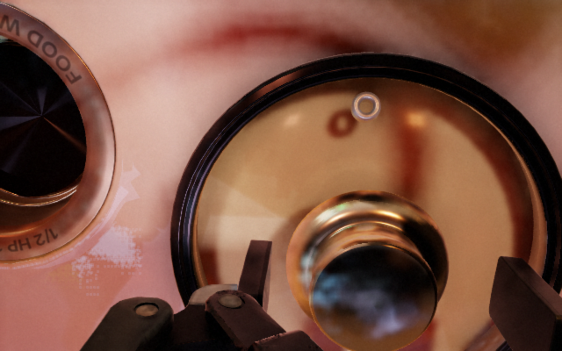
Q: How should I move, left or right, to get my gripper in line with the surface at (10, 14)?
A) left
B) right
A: A) left
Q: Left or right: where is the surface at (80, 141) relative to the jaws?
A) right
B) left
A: B) left
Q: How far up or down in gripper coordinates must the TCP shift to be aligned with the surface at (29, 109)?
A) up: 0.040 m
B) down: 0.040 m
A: A) up: 0.040 m
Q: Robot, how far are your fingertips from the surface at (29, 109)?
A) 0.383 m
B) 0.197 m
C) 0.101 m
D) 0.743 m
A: B) 0.197 m
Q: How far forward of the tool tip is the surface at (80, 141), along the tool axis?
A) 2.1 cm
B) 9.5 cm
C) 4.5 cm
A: B) 9.5 cm
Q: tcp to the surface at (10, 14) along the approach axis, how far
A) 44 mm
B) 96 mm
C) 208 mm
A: A) 44 mm
